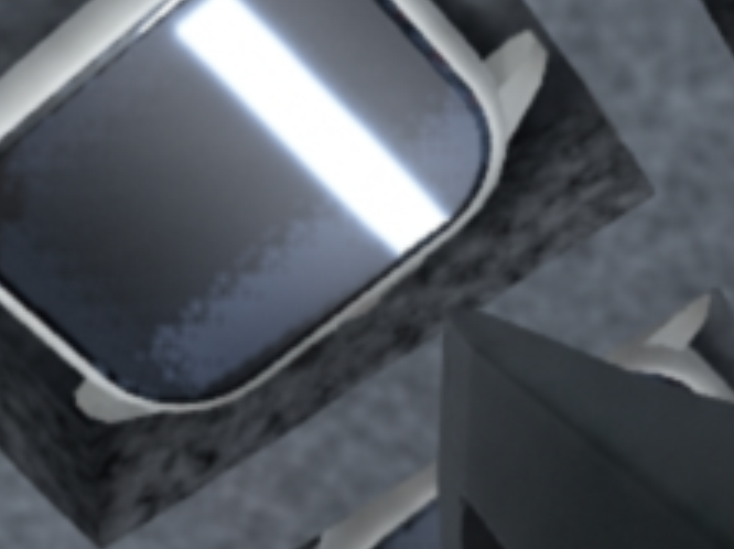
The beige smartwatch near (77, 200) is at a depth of 167 mm.
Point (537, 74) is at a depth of 174 mm.
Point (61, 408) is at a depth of 191 mm.
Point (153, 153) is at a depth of 166 mm.
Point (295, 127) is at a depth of 167 mm.
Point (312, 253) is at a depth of 174 mm.
